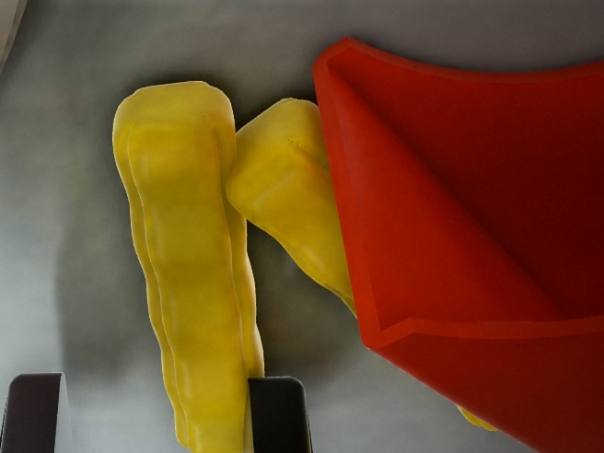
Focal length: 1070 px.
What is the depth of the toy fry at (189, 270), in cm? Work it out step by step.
True span ≈ 1.2 cm
Edges: (144, 276), (250, 263)
Span in pixels = √((250 − 144)² + (276 − 263)²) = 107 px
Distance = focal length × true span / span in pixels = 1070 × 1.2 / 107 = 12.0 cm
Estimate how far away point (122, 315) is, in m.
0.141
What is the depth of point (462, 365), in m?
0.091
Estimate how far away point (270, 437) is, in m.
0.124
